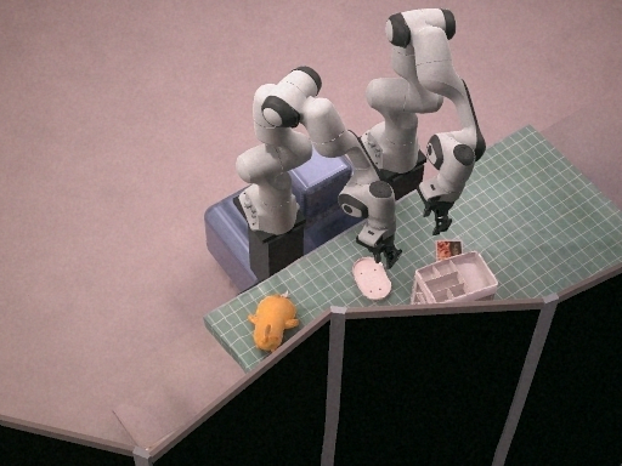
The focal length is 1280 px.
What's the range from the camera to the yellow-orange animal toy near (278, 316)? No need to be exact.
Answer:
The yellow-orange animal toy near (278, 316) is at a depth of 4.0 meters.
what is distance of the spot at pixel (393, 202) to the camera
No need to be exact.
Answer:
The spot at pixel (393, 202) is at a depth of 3.9 meters.
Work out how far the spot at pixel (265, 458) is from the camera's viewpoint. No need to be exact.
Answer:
Relative to the camera, the spot at pixel (265, 458) sits at a depth of 3.3 meters.
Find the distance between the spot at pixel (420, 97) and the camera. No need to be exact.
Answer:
The spot at pixel (420, 97) appears at a camera distance of 4.2 meters.
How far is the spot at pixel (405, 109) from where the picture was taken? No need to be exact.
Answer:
In camera coordinates, the spot at pixel (405, 109) has a depth of 4.2 meters.
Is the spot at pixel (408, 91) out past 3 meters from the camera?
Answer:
Yes.
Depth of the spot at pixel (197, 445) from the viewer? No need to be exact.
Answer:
The spot at pixel (197, 445) appears at a camera distance of 2.9 meters.
